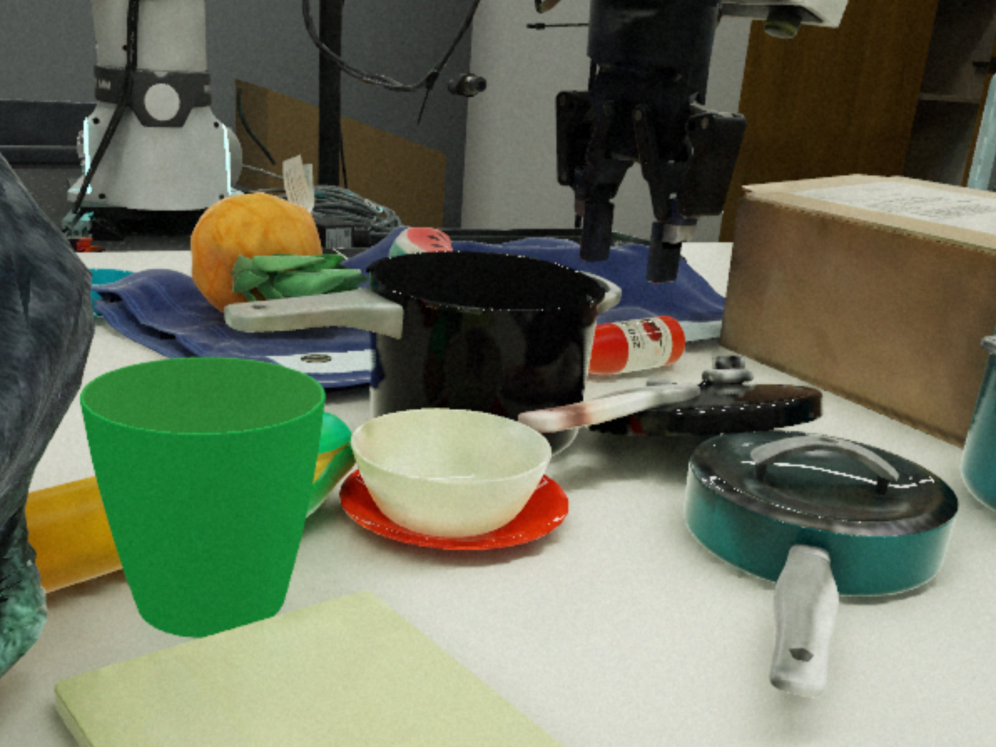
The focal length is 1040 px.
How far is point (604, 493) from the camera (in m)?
0.488
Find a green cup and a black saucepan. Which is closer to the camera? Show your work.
Green cup: pixel (203, 435), depth: about 30.7 cm
Black saucepan: pixel (523, 346), depth: about 47.7 cm
Depths: 30.7 < 47.7
Answer: green cup
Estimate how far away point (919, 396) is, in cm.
60.6
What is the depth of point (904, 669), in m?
0.365
